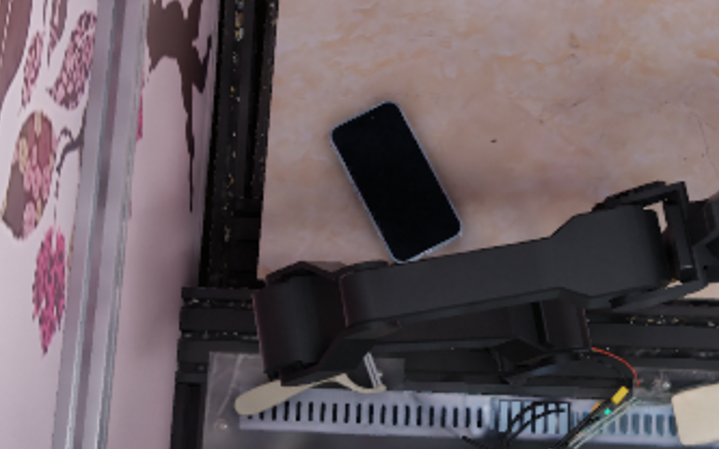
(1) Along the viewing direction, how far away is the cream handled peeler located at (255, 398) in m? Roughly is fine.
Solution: That's 1.5 m.
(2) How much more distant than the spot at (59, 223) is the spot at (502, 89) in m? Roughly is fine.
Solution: The gap is 0.5 m.
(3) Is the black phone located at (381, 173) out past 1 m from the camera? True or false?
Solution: true
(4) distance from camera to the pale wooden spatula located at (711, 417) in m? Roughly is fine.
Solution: Around 1.5 m.
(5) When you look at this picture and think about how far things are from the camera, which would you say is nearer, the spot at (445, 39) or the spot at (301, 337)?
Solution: The spot at (301, 337), by the look of it.
